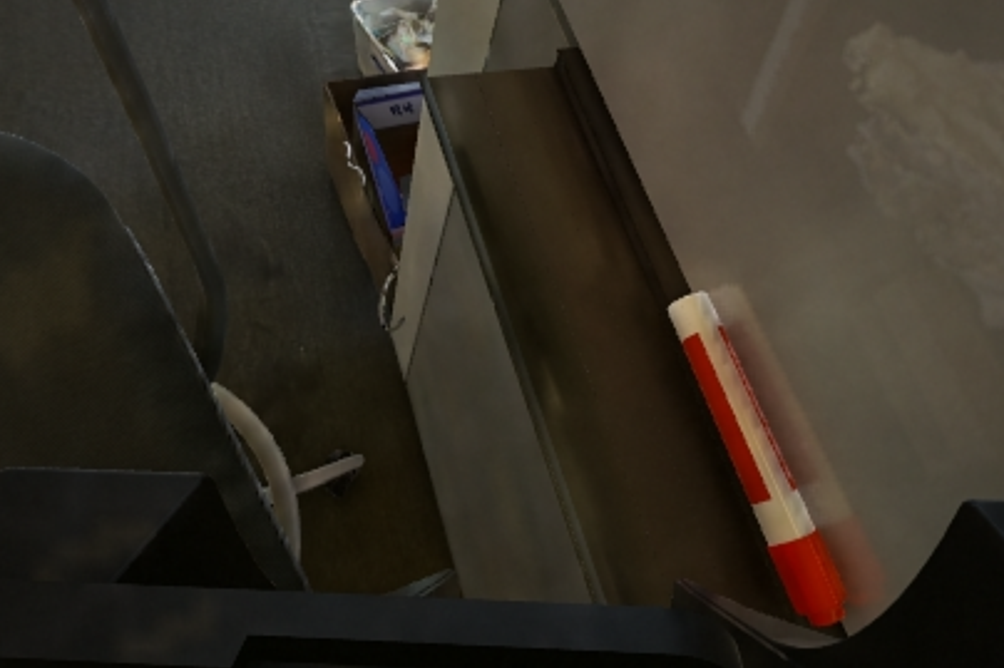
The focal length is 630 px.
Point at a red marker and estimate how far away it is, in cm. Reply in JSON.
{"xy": [697, 326], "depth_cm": 23.9}
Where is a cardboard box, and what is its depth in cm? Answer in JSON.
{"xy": [341, 103], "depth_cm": 111.5}
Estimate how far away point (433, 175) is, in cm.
62.8
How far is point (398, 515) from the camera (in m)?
1.033
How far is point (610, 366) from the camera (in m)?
0.254
